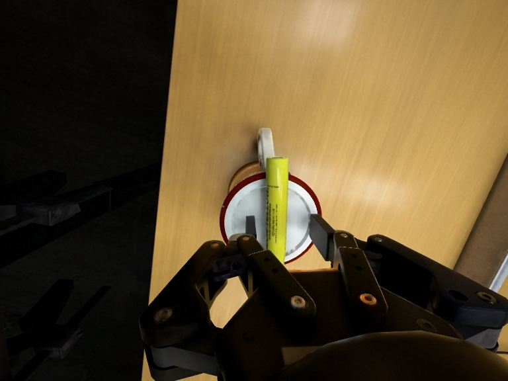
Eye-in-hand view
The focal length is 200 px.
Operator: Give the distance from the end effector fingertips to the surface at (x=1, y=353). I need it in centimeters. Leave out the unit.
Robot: 35.4
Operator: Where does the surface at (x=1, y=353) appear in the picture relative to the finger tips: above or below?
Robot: below
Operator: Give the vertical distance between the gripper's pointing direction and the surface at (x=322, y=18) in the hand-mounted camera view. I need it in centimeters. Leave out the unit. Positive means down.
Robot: -19.7
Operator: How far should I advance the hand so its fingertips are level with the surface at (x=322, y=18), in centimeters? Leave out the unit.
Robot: 9.7
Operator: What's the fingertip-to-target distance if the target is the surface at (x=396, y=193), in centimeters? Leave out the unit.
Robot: 20.3
